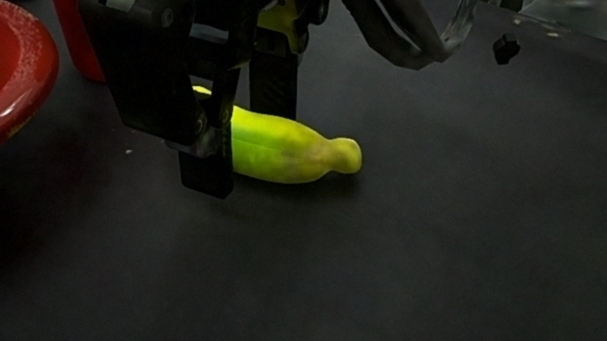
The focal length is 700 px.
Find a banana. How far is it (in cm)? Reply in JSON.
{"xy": [258, 148], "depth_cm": 30.2}
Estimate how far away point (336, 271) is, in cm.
27.8
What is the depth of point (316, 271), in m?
0.278
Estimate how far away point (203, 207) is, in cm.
30.4
